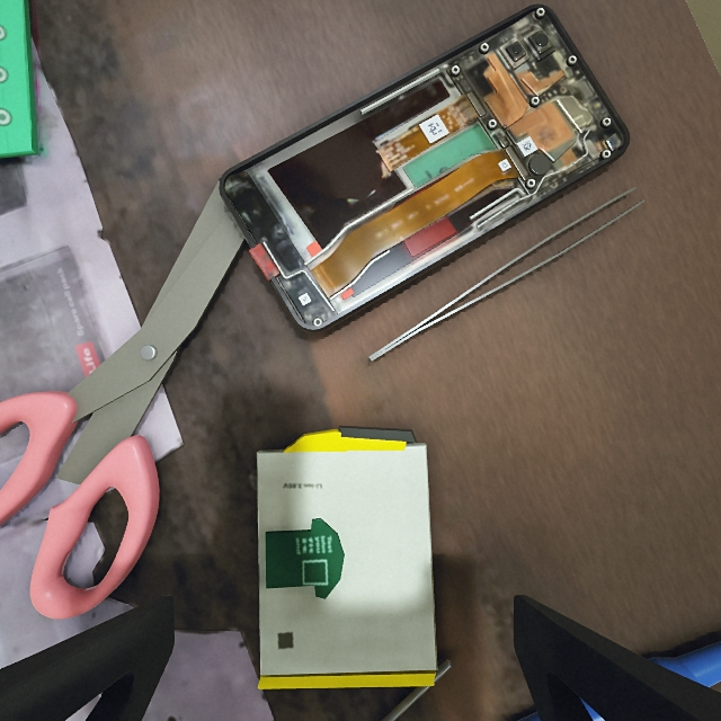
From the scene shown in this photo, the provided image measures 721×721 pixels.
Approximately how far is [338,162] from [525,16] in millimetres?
102

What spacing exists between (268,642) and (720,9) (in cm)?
34.1

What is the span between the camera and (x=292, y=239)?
0.128 metres

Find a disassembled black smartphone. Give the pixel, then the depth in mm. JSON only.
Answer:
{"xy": [412, 197], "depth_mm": 128}

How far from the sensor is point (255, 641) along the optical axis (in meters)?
0.133

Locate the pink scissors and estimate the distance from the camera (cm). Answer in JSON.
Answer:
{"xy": [114, 410], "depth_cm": 13.1}

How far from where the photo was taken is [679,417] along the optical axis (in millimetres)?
137

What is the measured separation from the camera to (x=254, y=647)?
0.133 meters

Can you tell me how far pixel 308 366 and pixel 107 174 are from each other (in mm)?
122

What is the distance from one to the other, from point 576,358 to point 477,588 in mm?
107

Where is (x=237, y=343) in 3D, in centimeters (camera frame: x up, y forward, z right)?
(0.8, 13.7, -5.3)

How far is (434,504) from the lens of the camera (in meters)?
0.135

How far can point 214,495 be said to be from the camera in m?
0.135

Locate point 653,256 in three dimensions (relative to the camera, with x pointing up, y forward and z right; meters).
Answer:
(0.046, 0.139, 0.129)

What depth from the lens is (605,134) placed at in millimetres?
133

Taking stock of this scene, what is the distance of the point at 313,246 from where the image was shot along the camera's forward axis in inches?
5.02
